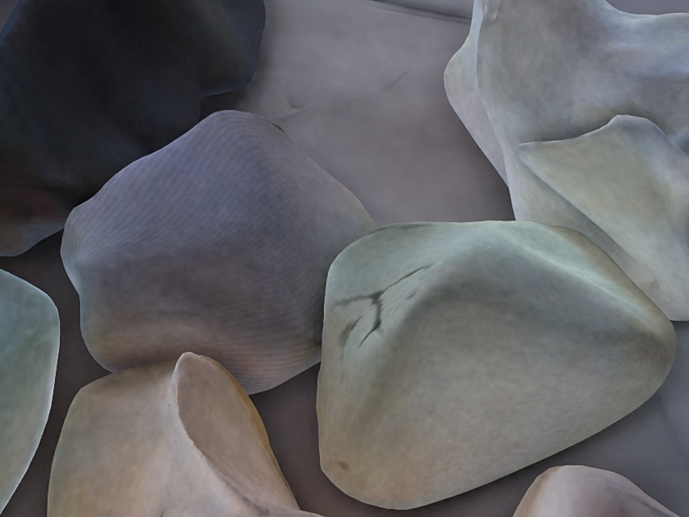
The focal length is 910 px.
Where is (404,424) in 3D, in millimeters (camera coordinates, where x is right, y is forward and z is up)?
(12, 175, -32)

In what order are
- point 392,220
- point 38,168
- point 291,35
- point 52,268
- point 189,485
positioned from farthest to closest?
point 291,35, point 392,220, point 52,268, point 38,168, point 189,485

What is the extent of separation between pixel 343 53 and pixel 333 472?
0.19 m

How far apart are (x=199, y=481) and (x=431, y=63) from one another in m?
0.21

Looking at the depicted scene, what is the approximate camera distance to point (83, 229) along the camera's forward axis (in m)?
0.20

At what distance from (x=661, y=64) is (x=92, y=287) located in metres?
0.15

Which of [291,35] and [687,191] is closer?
[687,191]

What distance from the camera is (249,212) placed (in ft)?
0.65

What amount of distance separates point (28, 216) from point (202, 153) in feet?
0.16

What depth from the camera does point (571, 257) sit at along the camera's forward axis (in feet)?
0.68

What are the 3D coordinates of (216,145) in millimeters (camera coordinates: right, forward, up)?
(-30, 211, 26)

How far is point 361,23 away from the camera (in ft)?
1.12

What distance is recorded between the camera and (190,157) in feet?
0.68

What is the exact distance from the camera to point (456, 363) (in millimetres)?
169

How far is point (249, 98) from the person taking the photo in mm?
306

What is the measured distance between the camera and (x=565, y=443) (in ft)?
0.67

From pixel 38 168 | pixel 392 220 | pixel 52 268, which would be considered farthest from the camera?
pixel 392 220

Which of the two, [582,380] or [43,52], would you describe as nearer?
[582,380]

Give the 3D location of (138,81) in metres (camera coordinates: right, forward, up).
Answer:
(-0.058, 0.253, 0.049)

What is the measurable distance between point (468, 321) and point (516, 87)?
0.09 meters

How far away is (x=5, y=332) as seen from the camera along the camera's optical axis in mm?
172

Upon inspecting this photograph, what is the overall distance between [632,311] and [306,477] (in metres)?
0.08

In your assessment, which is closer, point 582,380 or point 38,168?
point 582,380
